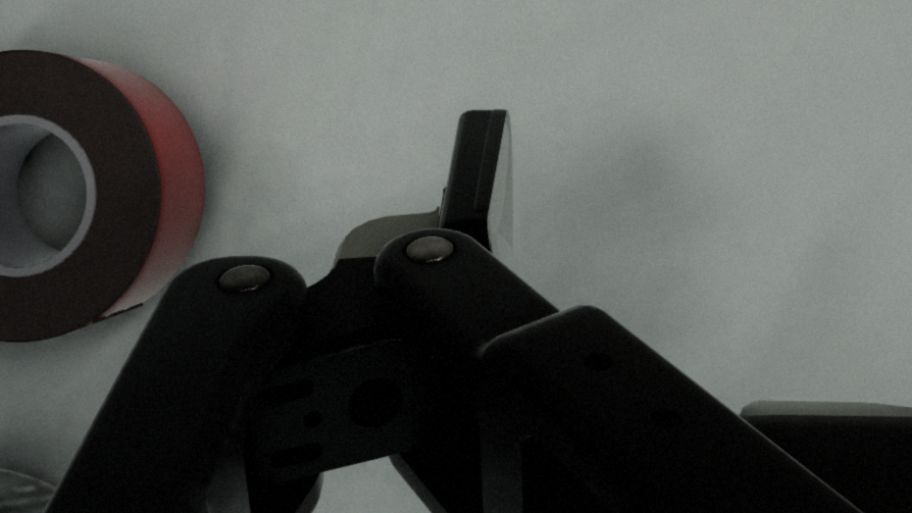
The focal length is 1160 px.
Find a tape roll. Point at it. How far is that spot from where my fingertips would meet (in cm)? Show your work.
Where the fingertips would meet: pixel (767, 144), depth ≈ 17.5 cm
Tape roll: pixel (128, 189), depth ≈ 20.8 cm
Ahead = object depth − fingertip depth = 20.8 − 17.5 = 3.3 cm
Right of the fingertips ≈ -10.7 cm
Down from the fingertips ≈ 1.0 cm
Distance = √(ahead² + right² + down²) = √(3.3² + (-10.7)² + 1.0²) = 11.2 cm
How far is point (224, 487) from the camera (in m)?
0.10
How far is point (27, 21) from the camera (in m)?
0.24
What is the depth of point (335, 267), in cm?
13.1
